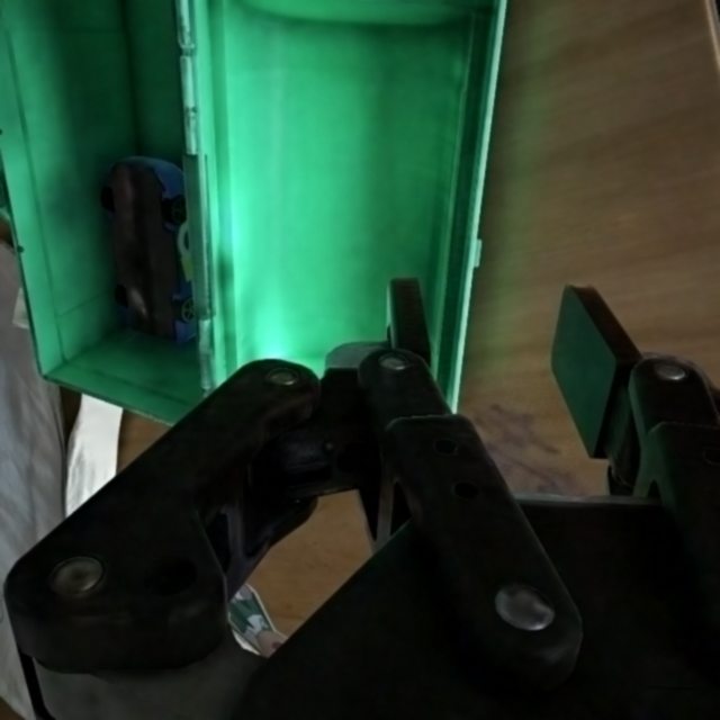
In camera coordinates, the surface at (x=170, y=245) has a depth of 26.8 centimeters.
The estimated distance from the surface at (x=170, y=245) to the surface at (x=223, y=255) is 4.9 centimeters.
The surface at (x=525, y=80) lies at roughly 21.3 centimeters from the camera.
From where the picture was taken, the surface at (x=37, y=691) is about 9.0 centimeters away.
The range from the camera to the surface at (x=9, y=180) is 24.2 centimeters.
